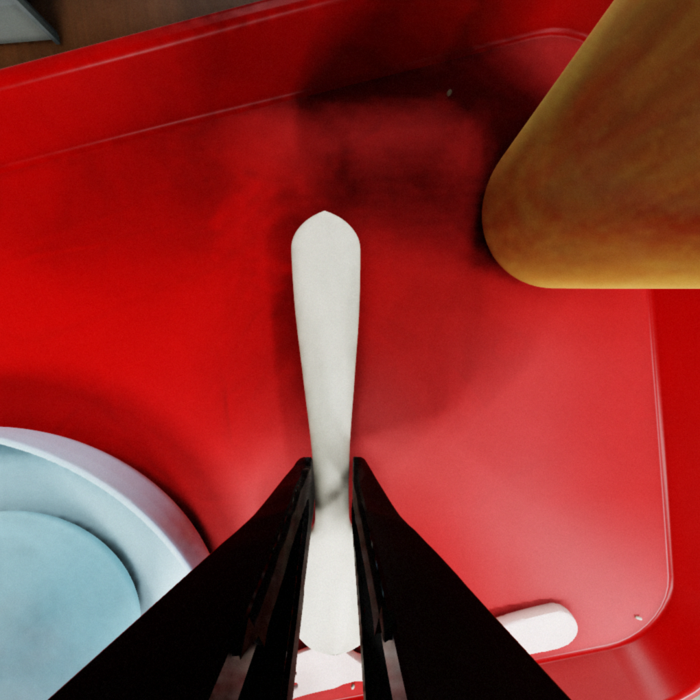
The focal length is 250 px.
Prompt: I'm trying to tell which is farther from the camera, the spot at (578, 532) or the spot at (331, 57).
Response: The spot at (578, 532)

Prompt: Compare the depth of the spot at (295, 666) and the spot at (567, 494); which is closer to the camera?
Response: The spot at (295, 666)

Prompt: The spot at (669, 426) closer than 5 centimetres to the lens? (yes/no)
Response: No

